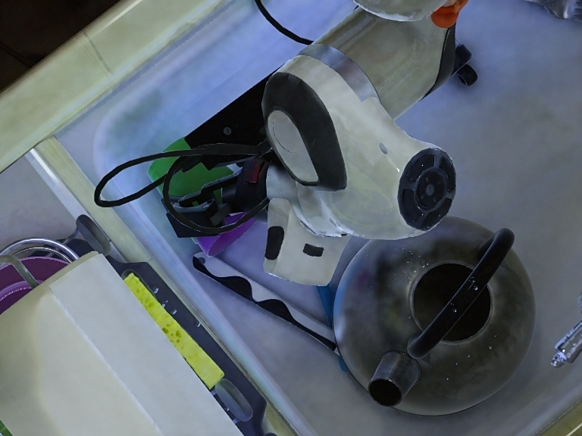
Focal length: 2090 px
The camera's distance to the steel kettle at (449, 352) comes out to 1.9 metres.
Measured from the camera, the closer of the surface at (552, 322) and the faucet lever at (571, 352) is the faucet lever at (571, 352).
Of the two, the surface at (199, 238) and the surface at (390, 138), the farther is the surface at (199, 238).
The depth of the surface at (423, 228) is 1.7 metres.
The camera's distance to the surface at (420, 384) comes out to 1.9 metres.
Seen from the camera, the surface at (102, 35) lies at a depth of 1.9 metres.
